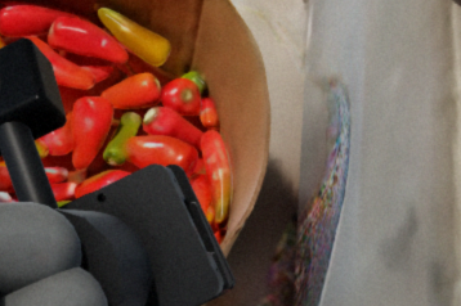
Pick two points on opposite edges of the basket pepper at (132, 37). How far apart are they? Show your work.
True span ≈ 7.7 cm
Endpoints: (100, 20), (168, 57)
Span in the image = √((168 − 100)² + (57 − 20)²) = 77 px
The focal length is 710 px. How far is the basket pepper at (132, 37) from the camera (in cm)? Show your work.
Distance from the camera = focal length × true span / span in the image = 710 × 7.7 / 77 = 71.0 cm
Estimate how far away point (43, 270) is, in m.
0.243
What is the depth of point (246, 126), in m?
0.671
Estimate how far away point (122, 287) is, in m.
0.267
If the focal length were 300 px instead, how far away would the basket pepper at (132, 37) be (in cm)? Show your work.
Distance from the camera = focal length × true span / span in the image = 300 × 7.7 / 77 = 30.0 cm
